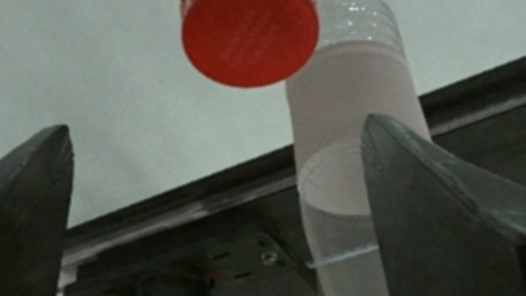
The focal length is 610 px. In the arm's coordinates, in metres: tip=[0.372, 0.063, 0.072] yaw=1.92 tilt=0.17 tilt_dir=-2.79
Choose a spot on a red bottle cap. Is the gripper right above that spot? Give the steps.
Red bottle cap: pixel (232, 33)
Spot straight below the gripper: (212, 11)
Error right in the picture ~ 0.005 m
Error up in the picture ~ -0.008 m
Picture right, in the arm's axes = (cos(yaw), sin(yaw)) = (cos(1.92), sin(1.92)) = (-0.342, 0.940)
Picture up, in the arm's axes = (-sin(yaw), cos(yaw)) = (-0.940, -0.342)
Move = error right * picture right + error up * picture up = 0.005 * (-0.342, 0.940) + (-0.008) * (-0.940, -0.342) = (0.006, 0.007) m
Goal = tip + move = (0.372, 0.063) + (0.006, 0.007) = (0.378, 0.070) m
Distance to move = sqrt(0.006**2 + 0.007**2) = 0.009 m
Lined up (within 0.02 m)? 0.009 < 0.02, so yes
